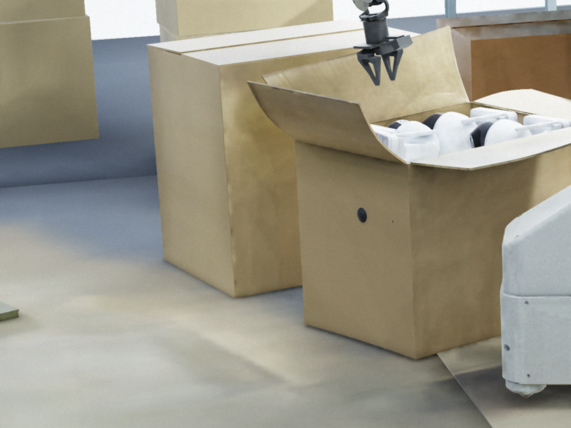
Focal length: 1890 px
pixel x=271, y=357 depth (from camera) (m) = 4.38
farther of pixel x=258, y=403 and pixel x=248, y=71 = pixel x=248, y=71
camera-to-pixel x=202, y=178 distance (m) = 4.96
viewer distance to pixel x=138, y=342 (m) = 4.55
